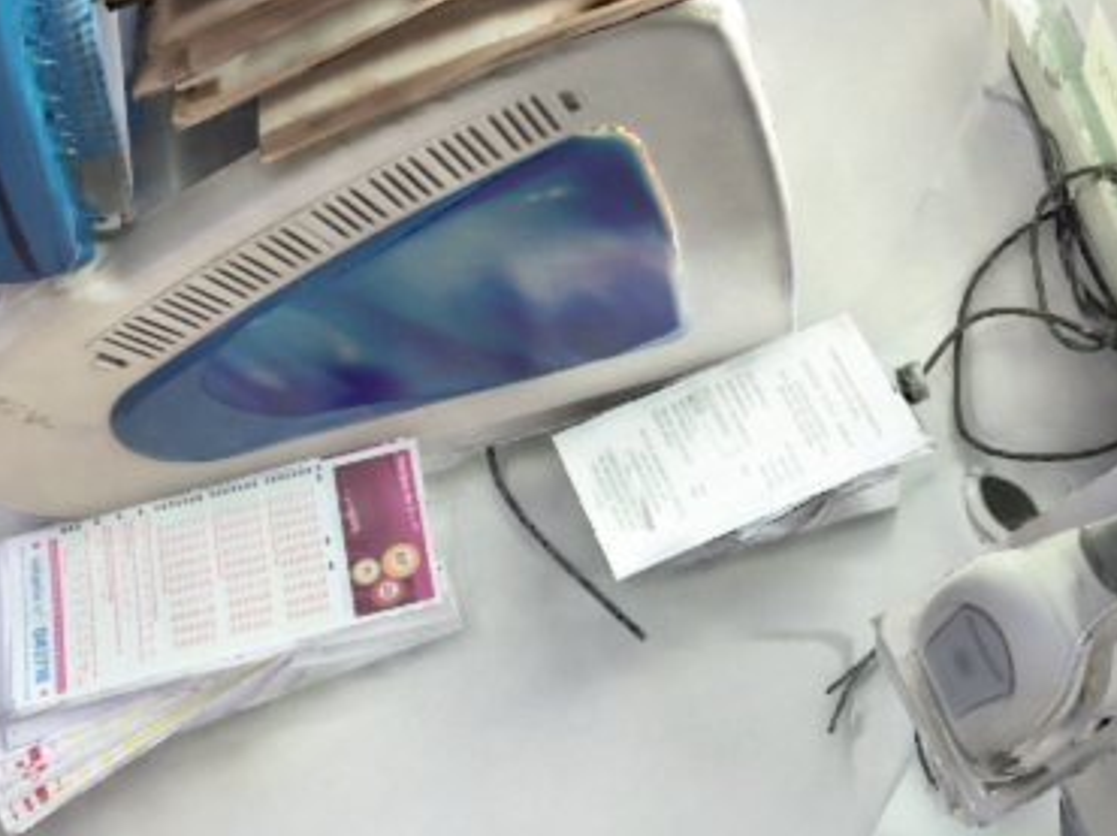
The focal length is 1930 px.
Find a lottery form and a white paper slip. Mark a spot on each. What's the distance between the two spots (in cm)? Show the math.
Lottery form: pixel (285, 553), depth: about 86.7 cm
White paper slip: pixel (822, 387), depth: about 91.9 cm
Offset in the image plane: about 25.3 cm
Depth offset = 91.9 - 86.7 = 5.2 cm
Distance = sqrt(offset in the image plane^2 + depth offset^2) = sqrt(25.3^2 + 5.2^2) = 25.8 cm
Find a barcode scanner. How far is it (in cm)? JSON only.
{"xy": [976, 650], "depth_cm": 68.9}
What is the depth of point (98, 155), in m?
0.718
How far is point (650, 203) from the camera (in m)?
0.805
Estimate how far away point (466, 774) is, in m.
0.880
